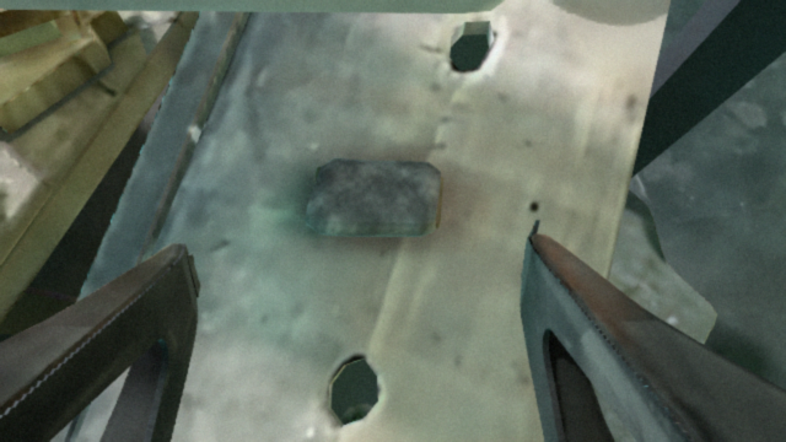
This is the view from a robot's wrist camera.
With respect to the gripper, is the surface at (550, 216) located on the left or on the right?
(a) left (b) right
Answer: (b)
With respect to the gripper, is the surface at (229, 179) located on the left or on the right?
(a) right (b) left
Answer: (b)
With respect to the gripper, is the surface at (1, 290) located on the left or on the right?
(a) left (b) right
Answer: (a)
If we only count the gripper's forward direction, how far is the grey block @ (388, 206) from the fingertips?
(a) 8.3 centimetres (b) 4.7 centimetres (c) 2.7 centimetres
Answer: (b)
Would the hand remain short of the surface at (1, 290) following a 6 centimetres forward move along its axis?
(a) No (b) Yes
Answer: (b)
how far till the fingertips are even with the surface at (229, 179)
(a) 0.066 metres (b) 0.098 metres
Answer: (a)
